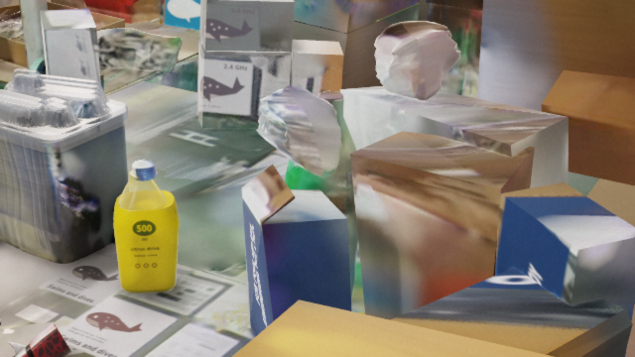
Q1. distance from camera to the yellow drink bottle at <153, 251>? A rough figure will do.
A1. 1.4 meters

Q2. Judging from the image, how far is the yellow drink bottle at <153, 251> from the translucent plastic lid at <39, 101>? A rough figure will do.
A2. 0.3 meters

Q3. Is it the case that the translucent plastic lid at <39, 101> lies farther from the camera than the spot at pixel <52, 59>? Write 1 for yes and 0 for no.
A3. 0

